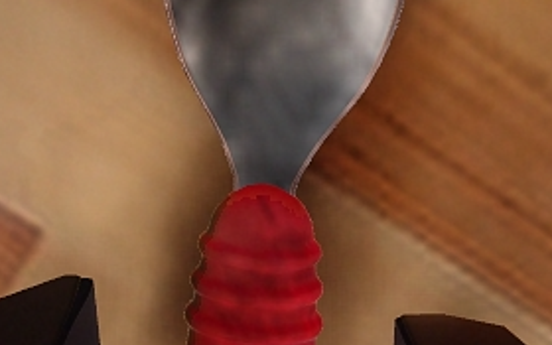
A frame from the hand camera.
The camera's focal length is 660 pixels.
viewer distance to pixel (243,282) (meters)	0.088
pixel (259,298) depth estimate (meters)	0.087
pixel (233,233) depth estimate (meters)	0.088
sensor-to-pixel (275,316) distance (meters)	0.088
